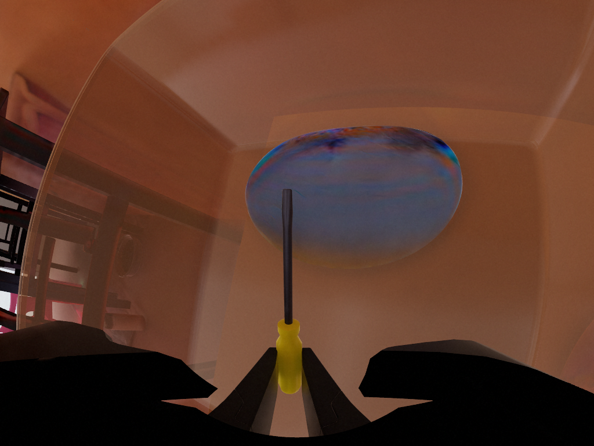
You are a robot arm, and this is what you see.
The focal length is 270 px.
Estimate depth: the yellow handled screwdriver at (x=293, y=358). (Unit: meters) 0.105
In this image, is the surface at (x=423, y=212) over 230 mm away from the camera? no
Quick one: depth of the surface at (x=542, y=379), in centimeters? 1.1
